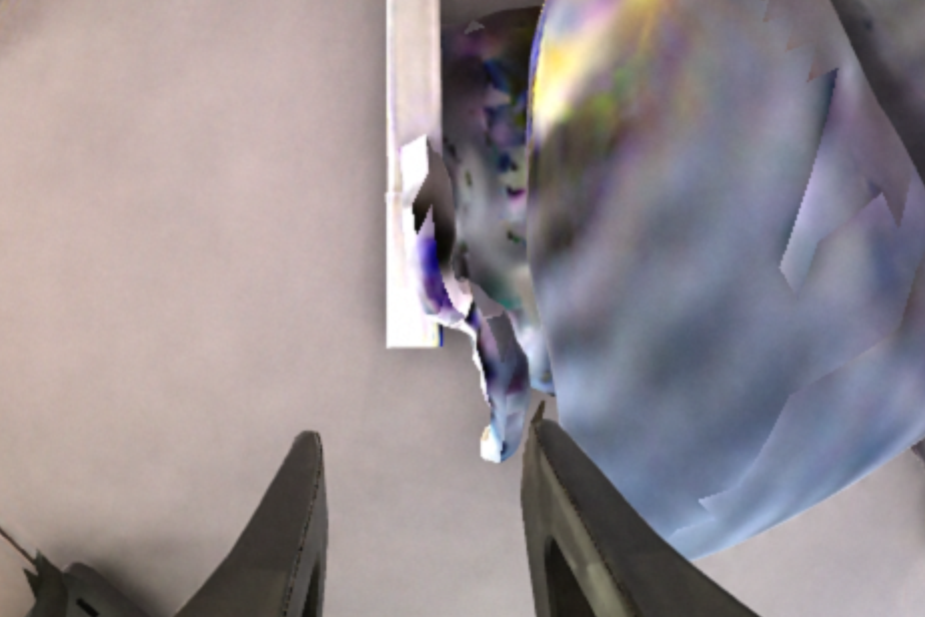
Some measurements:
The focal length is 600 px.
<question>Along the viewing direction, how far away is the long white bar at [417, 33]? (Unit: cm)</question>
<answer>17.2 cm</answer>
<question>Which of the point at [357, 499] and the point at [121, 283] sits nearer to my fingertips?</question>
<answer>The point at [357, 499]</answer>
<question>you're the gripper. is the point at [443, 359] less than 20 cm from your fingertips? (Y/N)</question>
<answer>Y</answer>
<question>Is the arm lined up on the long white bar, give or take 3 cm? (Y/N)</question>
<answer>N</answer>
